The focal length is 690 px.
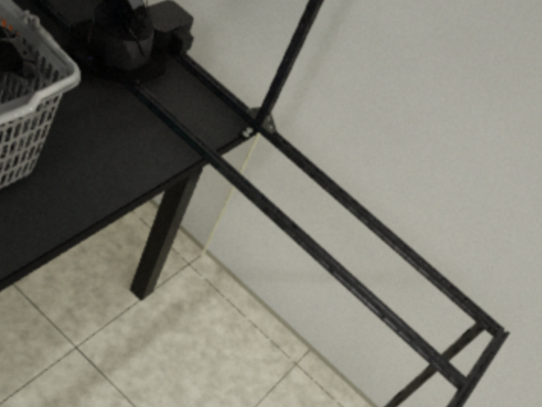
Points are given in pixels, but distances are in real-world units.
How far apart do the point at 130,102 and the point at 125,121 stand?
0.186 ft

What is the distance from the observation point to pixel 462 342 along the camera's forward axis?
142.4 cm

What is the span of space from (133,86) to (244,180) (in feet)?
1.014

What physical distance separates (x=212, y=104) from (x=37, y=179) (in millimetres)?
443

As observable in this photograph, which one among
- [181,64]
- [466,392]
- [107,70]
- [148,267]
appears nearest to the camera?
[466,392]

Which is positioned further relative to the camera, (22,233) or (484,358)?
(484,358)

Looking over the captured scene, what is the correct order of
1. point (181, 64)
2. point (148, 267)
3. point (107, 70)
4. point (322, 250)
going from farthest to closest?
point (148, 267) → point (181, 64) → point (107, 70) → point (322, 250)

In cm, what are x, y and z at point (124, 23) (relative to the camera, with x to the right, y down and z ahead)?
(-29.1, -35.5, 139.0)

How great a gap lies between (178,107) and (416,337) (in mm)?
677

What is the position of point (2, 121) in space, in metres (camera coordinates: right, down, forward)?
(-0.363, -0.111, 0.944)

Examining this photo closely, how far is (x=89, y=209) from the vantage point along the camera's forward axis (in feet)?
4.000

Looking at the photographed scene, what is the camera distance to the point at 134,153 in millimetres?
1344

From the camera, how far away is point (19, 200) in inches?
46.47

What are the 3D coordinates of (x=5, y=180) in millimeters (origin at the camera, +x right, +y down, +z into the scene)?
(-439, -37, 1149)

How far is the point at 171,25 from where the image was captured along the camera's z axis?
1.530m

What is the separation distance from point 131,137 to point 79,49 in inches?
9.26

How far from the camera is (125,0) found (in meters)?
1.354

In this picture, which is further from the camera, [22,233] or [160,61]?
[160,61]

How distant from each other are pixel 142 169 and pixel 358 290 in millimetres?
469

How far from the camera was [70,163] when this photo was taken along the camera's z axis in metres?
1.271

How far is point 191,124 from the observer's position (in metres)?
1.452

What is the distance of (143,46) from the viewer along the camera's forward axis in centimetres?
143.5

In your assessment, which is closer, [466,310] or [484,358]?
[484,358]
